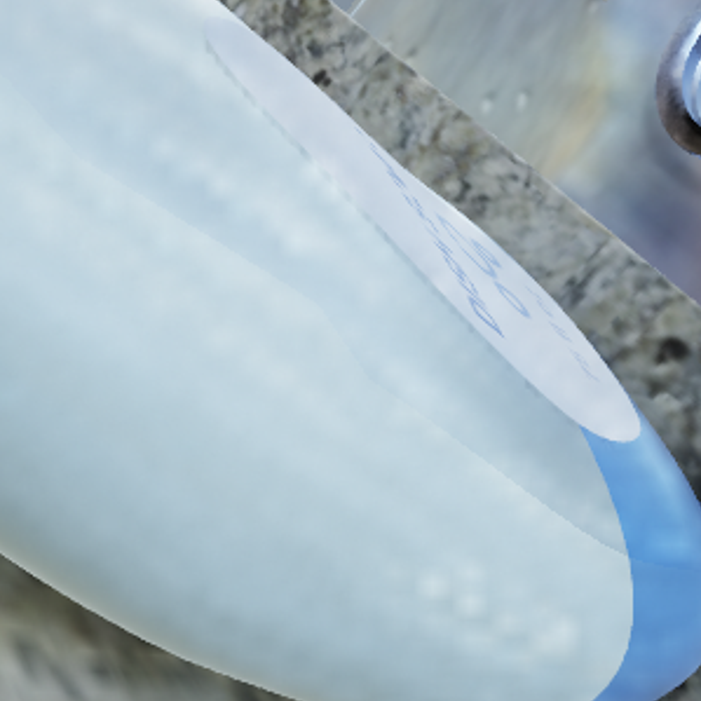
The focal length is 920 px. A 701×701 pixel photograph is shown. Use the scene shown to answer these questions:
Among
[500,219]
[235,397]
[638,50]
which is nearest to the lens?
[235,397]

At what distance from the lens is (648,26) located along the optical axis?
1.722 feet

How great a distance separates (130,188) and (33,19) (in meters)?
0.020

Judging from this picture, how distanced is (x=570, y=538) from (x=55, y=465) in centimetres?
8.1

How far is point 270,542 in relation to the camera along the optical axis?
102 millimetres

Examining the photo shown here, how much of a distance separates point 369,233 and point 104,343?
47mm

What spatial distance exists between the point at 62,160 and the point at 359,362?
38mm

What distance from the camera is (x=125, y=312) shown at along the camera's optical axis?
0.307 feet

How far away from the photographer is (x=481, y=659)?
0.410 feet

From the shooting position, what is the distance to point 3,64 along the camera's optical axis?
9.5 centimetres

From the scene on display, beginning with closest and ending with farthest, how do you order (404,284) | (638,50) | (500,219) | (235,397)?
(235,397) < (404,284) < (500,219) < (638,50)

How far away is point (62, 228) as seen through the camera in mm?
92

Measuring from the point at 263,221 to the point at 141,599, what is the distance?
4.6 centimetres

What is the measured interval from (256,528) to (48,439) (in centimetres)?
2.4

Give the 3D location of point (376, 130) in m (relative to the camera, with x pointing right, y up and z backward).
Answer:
(0.011, 0.084, -0.376)

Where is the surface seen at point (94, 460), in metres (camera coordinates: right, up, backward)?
(-0.026, -0.011, -0.094)

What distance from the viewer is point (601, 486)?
0.532 ft

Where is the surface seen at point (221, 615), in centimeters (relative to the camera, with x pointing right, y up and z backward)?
(-1.5, -3.1, -10.6)

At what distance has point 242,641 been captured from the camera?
109 millimetres

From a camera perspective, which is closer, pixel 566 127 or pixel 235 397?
pixel 235 397

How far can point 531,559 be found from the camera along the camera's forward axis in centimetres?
12.8
